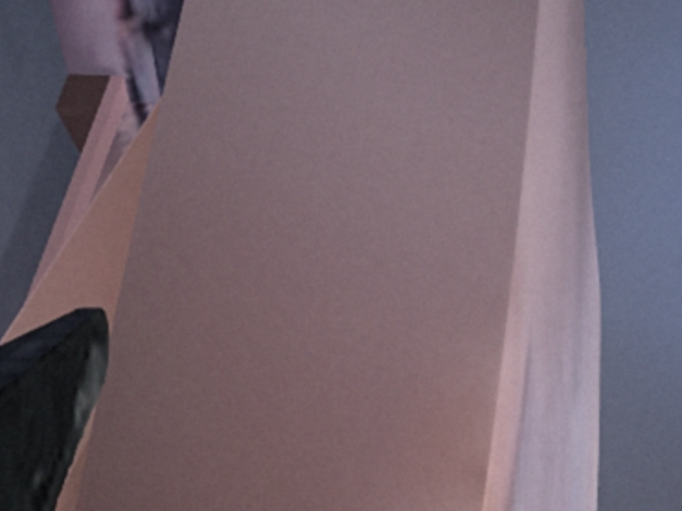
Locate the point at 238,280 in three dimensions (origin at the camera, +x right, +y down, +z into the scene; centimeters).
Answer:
(-1.3, 0.3, 16.5)

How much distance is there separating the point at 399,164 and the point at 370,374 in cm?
2.8

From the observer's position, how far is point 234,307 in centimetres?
16.4

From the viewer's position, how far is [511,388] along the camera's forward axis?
0.529 ft

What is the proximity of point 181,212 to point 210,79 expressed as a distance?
0.019 metres

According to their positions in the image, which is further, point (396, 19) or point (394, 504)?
point (396, 19)

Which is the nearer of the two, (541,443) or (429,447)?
(429,447)

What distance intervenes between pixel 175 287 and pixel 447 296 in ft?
0.115

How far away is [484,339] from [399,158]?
0.087 ft

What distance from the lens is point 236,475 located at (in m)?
0.158

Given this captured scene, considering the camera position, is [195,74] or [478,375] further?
[195,74]

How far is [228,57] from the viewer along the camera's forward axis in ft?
0.577

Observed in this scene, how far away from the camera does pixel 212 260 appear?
16.7 centimetres

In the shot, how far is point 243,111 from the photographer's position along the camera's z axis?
6.80 inches

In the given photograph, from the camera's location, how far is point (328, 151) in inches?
6.63

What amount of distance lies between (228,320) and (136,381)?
0.54 inches

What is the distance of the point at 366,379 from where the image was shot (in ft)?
0.517

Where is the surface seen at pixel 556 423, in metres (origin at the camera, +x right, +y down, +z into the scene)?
(0.035, 0.028, 0.210)

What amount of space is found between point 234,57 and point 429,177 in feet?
0.106

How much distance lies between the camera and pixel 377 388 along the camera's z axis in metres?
0.157

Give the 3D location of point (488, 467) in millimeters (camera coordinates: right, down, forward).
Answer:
(17, 25, 152)
